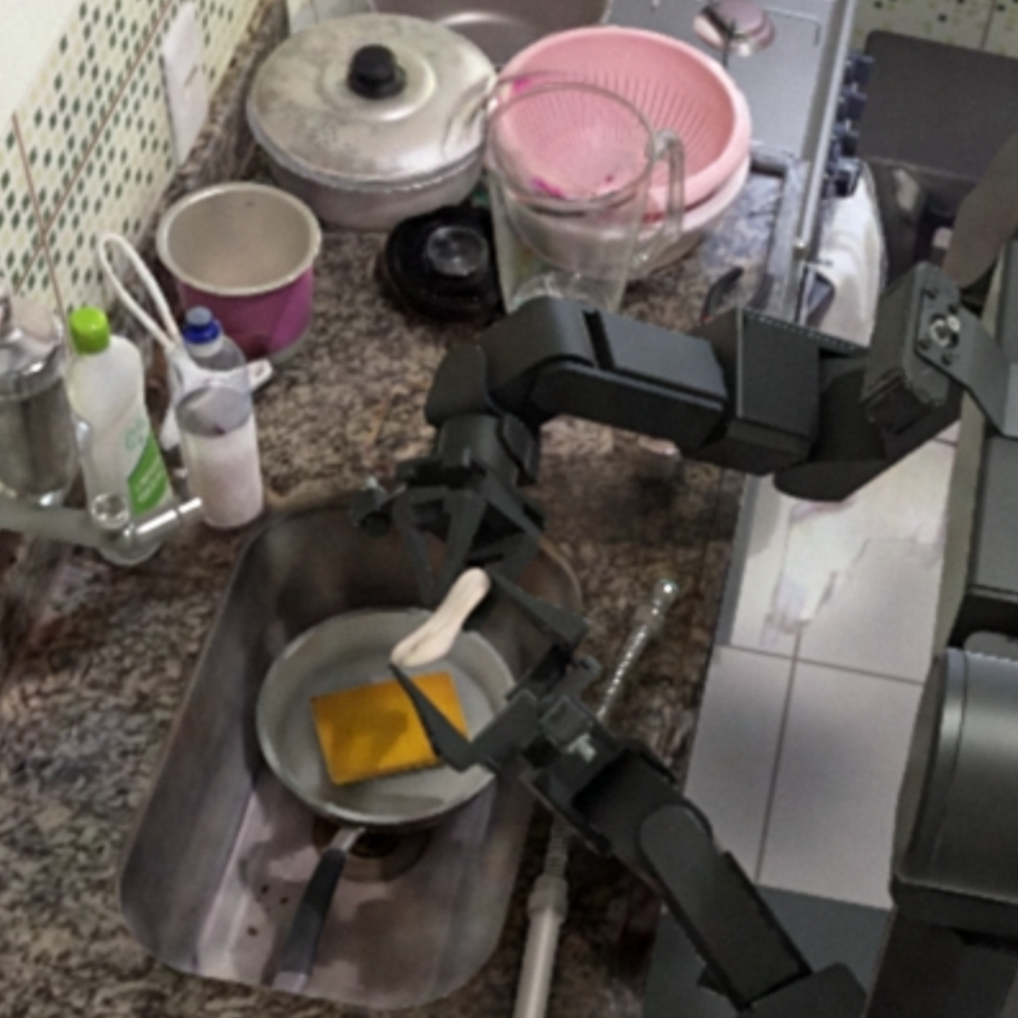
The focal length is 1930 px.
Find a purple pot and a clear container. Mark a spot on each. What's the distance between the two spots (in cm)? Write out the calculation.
Purple pot: at (242, 232), depth: about 161.9 cm
Clear container: at (596, 152), depth: about 158.6 cm
Offset across the image: about 30.6 cm
Depth offset = 161.9 - 158.6 = 3.3 cm
Straight-line distance = sqrt(offset across the image^2 + depth offset^2) = sqrt(30.6^2 + 3.3^2) = 30.8 cm
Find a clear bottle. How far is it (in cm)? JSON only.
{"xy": [203, 391], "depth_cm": 139.0}
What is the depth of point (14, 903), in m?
1.330
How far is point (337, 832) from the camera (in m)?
1.570
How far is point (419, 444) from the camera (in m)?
1.601
